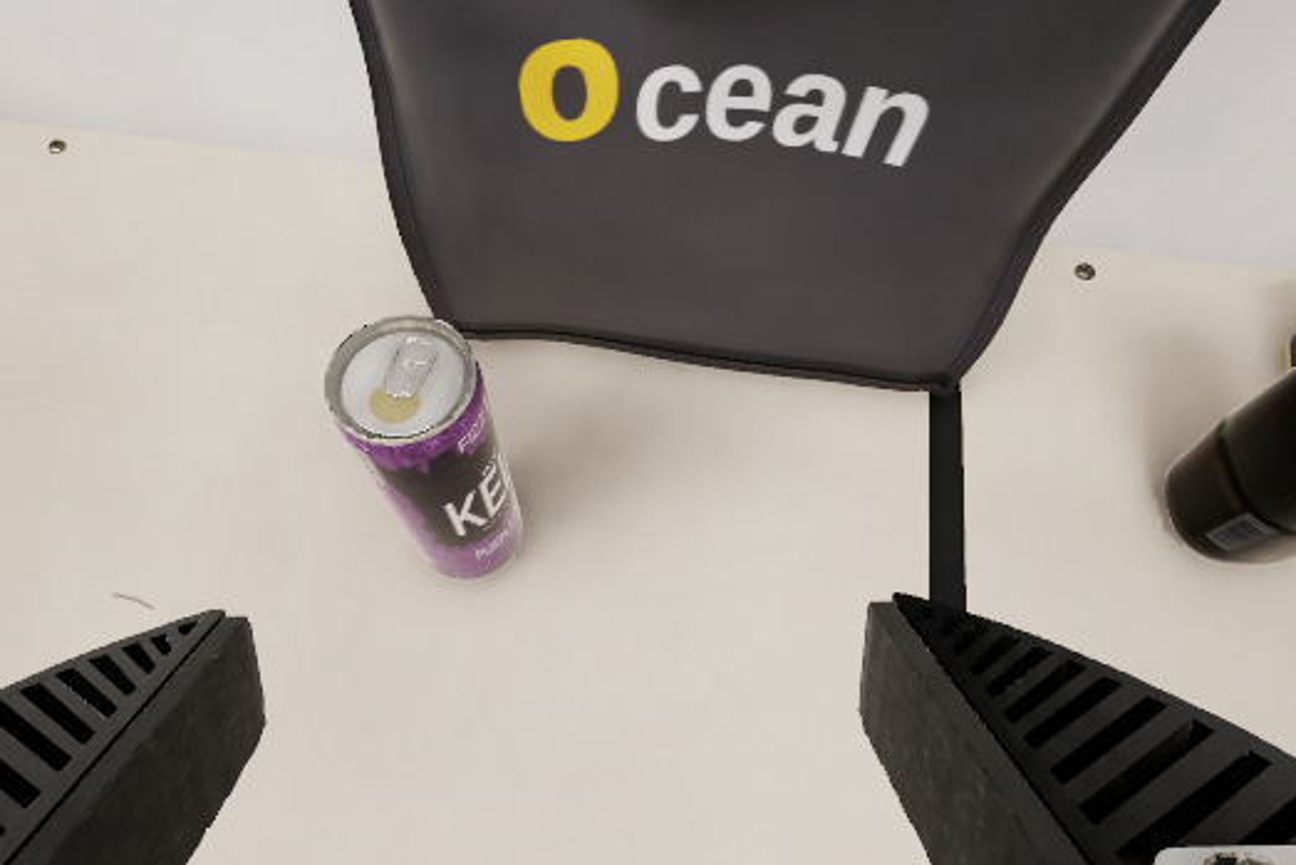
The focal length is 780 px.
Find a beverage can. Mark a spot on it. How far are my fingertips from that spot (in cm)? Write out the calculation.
Where the fingertips would meet: at (560, 661), depth ≈ 12.6 cm
Beverage can: at (422, 425), depth ≈ 27.4 cm
Ahead = object depth - fingertip depth = 27.4 - 12.6 = 14.8 cm
Right of the fingertips ≈ -5.5 cm
Down from the fingertips ≈ -4.7 cm
Straight-line distance = √(ahead² + right² + down²) = √(14.8² + (-5.5)² + (-4.7)²) = 16.5 cm
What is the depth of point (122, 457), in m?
0.440
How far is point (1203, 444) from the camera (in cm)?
38.1
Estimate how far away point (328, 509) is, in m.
0.424
